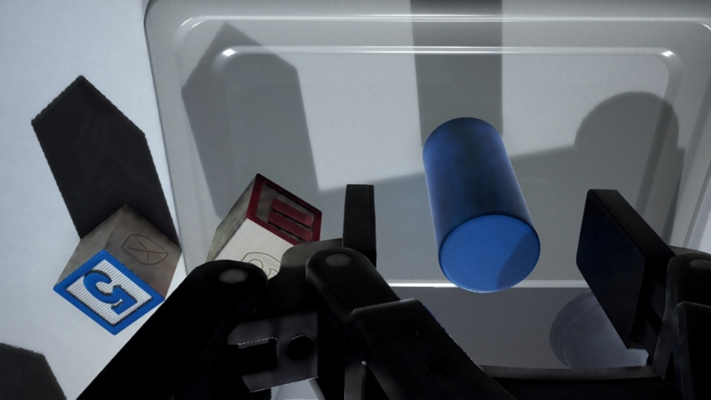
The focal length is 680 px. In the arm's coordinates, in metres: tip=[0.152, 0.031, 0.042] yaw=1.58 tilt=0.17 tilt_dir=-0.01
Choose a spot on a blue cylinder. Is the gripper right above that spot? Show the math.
Blue cylinder: pixel (459, 151)
Where the gripper would land: (444, 98)
Gap right in the image ≈ 0.003 m
Gap up in the image ≈ -0.008 m
Image right, in the arm's axes = (cos(yaw), sin(yaw)) = (cos(1.58), sin(1.58)) = (-0.009, 1.000)
Image up, in the arm's axes = (-sin(yaw), cos(yaw)) = (-1.000, -0.009)
Move = gap right × image right + gap up × image up = 0.003 × (-0.009, 1.000) + (-0.008) × (-1.000, -0.009) = (0.008, 0.003) m
New position = tip + move = (0.152, 0.031) + (0.008, 0.003) = (0.160, 0.034) m
Distance to move = √(0.008² + 0.003²) = 0.009 m
Lined up (within 0.02 m)? 0.009 < 0.02, so yes
